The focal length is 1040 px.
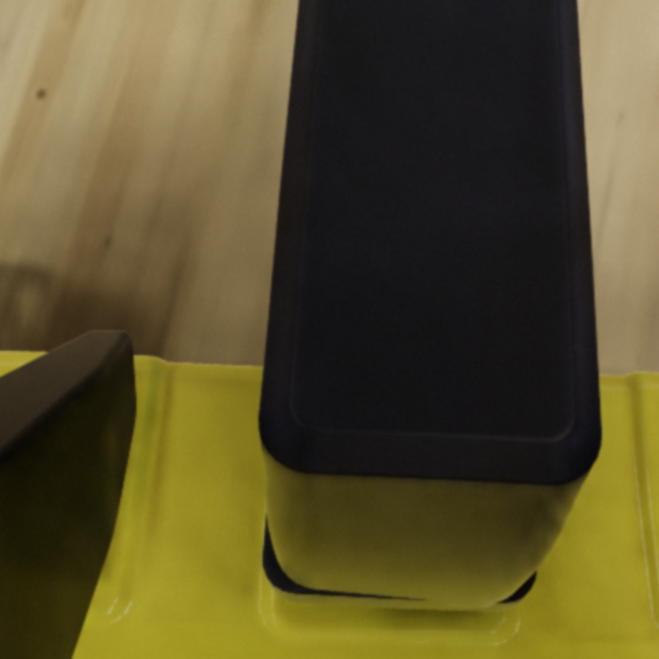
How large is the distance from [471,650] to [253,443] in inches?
1.78

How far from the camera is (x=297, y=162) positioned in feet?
0.329

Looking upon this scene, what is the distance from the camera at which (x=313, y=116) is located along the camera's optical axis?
0.331 feet

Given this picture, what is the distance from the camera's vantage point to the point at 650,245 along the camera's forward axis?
0.681 feet

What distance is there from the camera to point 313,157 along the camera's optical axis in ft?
0.325

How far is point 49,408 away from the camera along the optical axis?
86 mm

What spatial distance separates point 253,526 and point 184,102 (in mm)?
95

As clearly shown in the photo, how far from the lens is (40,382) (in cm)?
9.2

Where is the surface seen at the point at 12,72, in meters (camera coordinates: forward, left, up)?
(0.217, 0.066, 0.054)

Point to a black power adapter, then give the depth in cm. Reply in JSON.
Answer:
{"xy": [470, 151], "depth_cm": 9.9}

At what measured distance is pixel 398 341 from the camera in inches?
3.60

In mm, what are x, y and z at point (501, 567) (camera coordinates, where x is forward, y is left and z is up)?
(114, -19, -26)

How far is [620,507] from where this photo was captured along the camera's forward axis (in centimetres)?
16.1

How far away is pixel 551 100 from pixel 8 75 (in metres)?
0.148

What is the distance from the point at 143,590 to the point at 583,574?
0.066 m
